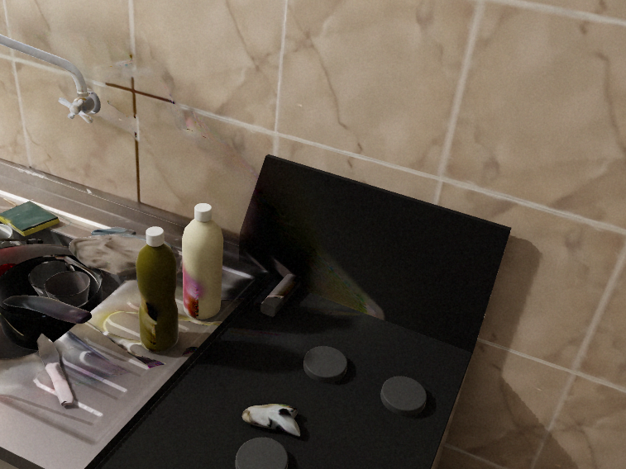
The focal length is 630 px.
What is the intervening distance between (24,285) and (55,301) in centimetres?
24.0

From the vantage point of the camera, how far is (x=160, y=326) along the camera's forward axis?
116.5cm

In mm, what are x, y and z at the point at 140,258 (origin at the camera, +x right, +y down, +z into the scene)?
(-301, 41, 1101)

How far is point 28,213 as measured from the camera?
152.0 cm

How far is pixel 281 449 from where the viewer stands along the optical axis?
103.6cm

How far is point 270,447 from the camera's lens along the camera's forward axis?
1.038 m

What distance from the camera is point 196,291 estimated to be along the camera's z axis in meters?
1.247

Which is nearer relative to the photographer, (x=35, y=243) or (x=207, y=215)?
(x=207, y=215)

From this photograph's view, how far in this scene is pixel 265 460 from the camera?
1.016 meters

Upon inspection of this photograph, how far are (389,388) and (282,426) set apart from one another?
0.713 feet

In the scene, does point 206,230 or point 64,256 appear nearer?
point 206,230

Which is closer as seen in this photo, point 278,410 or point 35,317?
point 278,410

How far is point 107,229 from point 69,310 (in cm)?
34.4

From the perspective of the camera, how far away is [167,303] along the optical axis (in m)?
1.151

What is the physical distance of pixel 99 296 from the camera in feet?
4.439

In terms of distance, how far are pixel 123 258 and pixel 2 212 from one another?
1.206 feet

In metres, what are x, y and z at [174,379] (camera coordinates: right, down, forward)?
(-0.254, 0.265, 1.164)
